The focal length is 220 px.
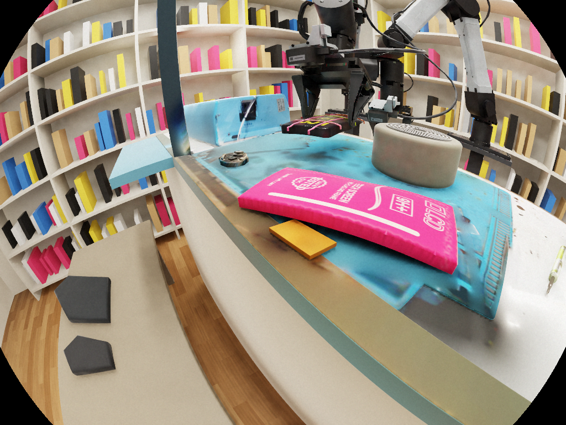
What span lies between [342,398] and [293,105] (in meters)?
1.900

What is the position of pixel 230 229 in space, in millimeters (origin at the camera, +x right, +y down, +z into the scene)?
(-44, 15, 176)

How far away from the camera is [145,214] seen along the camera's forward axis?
4.729 ft

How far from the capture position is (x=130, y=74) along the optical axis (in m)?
0.963

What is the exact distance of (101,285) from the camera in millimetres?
520

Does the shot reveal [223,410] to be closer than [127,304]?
Yes

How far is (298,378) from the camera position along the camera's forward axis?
0.219 metres

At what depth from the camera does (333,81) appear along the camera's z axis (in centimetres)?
31.3

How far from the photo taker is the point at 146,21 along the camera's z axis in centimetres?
82.3

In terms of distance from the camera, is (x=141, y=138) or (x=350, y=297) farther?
(x=141, y=138)

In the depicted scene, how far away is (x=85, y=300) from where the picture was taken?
45.4 cm

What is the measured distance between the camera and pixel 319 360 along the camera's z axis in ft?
0.441

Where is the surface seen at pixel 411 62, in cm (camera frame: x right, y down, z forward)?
(96.1, -112.2, 113.6)

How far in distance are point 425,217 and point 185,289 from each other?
1.207m

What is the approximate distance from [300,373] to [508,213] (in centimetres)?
30.6

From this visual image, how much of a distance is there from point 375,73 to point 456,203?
35.4 centimetres

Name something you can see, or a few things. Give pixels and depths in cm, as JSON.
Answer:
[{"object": "pink packet", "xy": [339, 202], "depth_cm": 14.9}, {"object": "orange-yellow rectangular block", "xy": [298, 233], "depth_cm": 14.6}, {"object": "black display box", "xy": [322, 122], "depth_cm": 26.9}]

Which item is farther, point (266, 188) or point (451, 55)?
point (451, 55)
